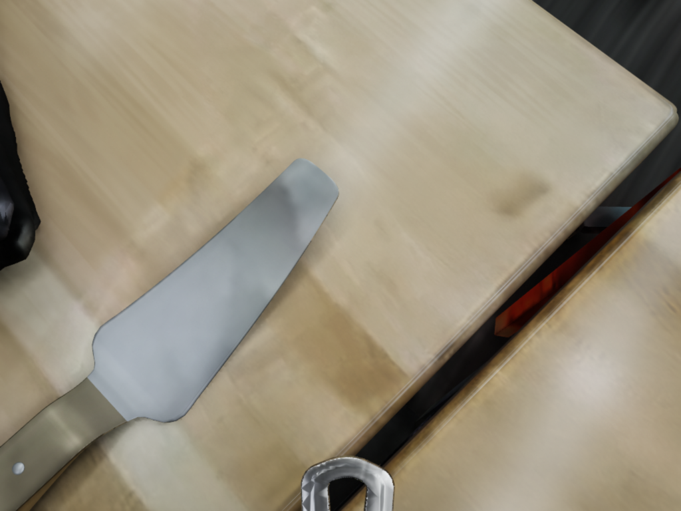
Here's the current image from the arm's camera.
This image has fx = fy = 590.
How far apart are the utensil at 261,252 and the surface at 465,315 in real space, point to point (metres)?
Approx. 0.088 m

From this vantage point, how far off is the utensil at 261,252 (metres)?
Approx. 0.243 m

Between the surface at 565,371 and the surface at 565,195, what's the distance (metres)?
Approx. 0.078 m

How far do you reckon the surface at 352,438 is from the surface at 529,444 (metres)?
Approx. 0.068 m

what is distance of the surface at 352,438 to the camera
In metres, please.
Approx. 0.227 m

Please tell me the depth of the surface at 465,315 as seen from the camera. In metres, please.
Approx. 0.243 m

